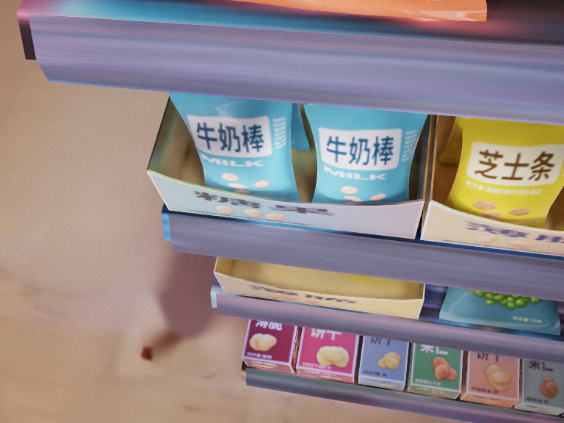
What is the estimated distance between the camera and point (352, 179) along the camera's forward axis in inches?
23.54

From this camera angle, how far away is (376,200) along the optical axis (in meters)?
0.631

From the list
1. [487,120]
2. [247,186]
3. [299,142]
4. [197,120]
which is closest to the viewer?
[487,120]

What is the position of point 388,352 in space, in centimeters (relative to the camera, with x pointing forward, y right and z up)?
(117.9, 20.0, -26.6)

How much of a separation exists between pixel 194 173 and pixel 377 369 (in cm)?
61.2

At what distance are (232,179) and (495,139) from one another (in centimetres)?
25.7

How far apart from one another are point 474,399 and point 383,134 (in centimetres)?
79.9

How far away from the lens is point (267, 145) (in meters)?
0.593

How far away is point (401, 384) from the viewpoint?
3.828ft

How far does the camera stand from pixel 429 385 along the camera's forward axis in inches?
45.27

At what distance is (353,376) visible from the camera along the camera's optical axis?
1.181 metres

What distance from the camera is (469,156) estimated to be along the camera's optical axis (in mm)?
554

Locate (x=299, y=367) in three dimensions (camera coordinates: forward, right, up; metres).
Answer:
(1.199, 0.034, -0.299)

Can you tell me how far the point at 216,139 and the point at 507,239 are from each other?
0.311 metres

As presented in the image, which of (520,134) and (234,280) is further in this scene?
(234,280)

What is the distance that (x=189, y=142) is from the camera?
0.763 m

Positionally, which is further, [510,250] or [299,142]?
[299,142]

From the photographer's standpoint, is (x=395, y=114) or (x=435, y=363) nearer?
(x=395, y=114)

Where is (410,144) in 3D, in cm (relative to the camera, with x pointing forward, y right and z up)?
(56.5, 11.5, 6.1)

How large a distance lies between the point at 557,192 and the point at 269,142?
0.883ft

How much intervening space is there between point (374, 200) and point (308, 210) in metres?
0.072

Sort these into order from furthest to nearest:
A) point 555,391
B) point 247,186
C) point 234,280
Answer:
point 555,391 → point 234,280 → point 247,186

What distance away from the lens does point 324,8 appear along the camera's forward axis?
39.0 centimetres
